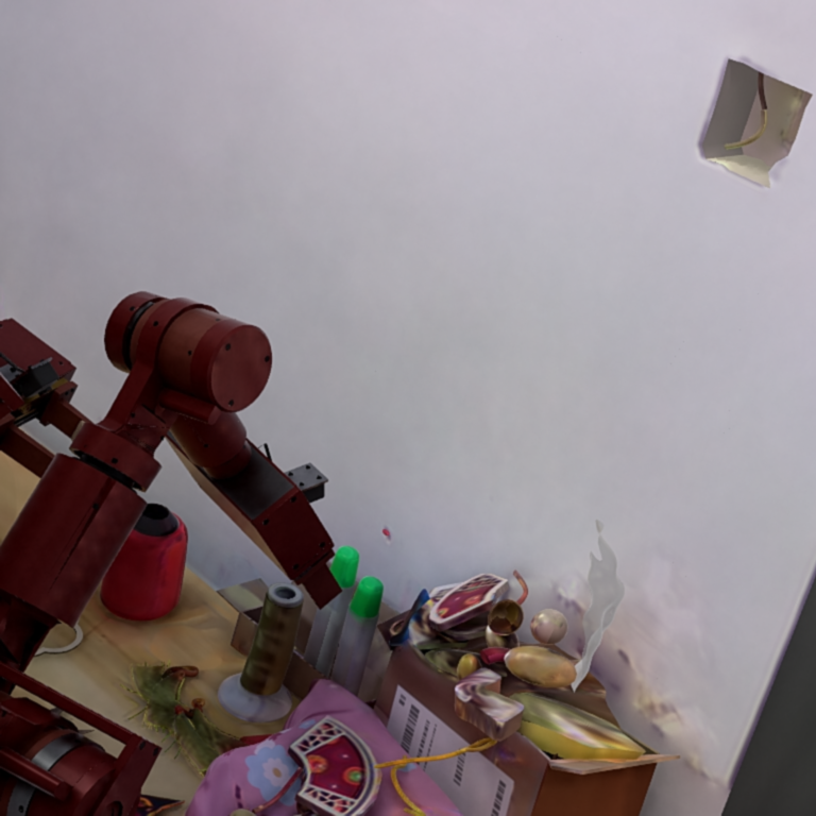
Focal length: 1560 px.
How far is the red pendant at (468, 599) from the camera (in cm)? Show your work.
Actual size ≈ 7.3 cm
Edge pixels: (429, 619), (507, 580)
Apparent size = sqrt((507 - 429)^2 + (619 - 580)^2) = 87 px
Depth = focal length * actual size / apparent size = 1560 * 7.3 / 87 = 130.9 cm
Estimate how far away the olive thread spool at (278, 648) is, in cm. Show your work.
Actual size ≈ 11.8 cm
Edge pixels: (243, 720), (303, 599)
Apparent size = sqrt((303 - 243)^2 + (720 - 599)^2) = 135 px
Depth = focal length * actual size / apparent size = 1560 * 11.8 / 135 = 136.4 cm
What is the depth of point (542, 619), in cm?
125.0
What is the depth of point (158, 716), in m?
1.298
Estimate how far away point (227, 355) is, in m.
1.003
